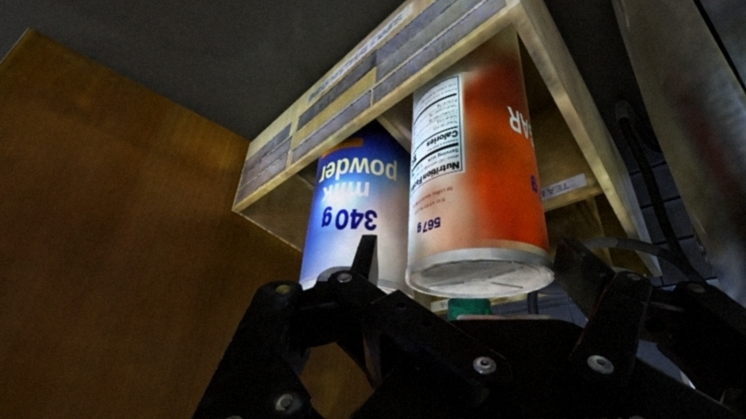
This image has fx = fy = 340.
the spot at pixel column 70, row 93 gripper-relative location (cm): 28.0 to the left, 7.0 up, 12.9 forward
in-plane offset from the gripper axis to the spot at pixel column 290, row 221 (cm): 15.5 to the left, 6.0 down
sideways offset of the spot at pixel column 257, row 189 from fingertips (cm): 15.8 to the left
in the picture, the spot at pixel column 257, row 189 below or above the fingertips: above
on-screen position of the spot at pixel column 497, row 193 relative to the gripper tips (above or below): above
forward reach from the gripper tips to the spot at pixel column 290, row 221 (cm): 18.9
